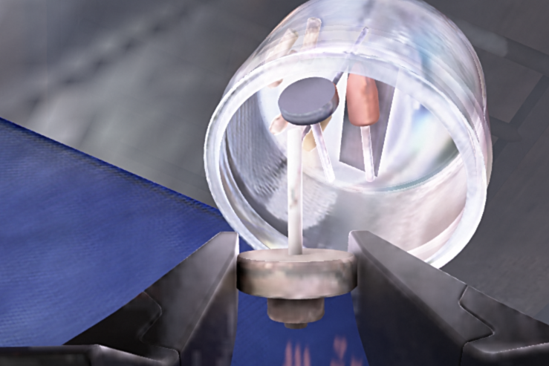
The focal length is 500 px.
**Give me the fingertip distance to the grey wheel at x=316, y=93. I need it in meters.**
0.060

